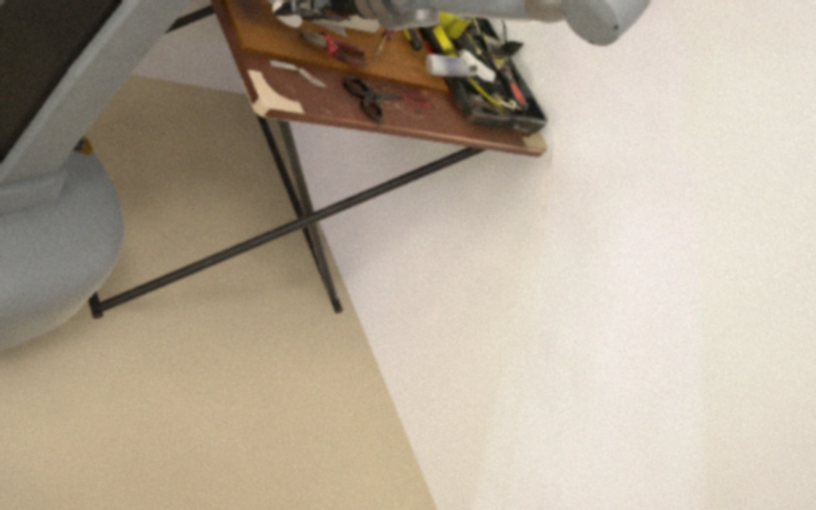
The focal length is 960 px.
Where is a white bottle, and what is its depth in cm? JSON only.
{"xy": [455, 67], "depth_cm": 190.2}
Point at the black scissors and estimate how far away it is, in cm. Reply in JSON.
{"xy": [367, 96], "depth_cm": 172.6}
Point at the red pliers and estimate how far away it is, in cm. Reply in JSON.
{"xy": [321, 42], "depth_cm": 170.2}
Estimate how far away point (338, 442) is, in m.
2.22
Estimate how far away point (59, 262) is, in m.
1.70
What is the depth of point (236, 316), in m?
2.25
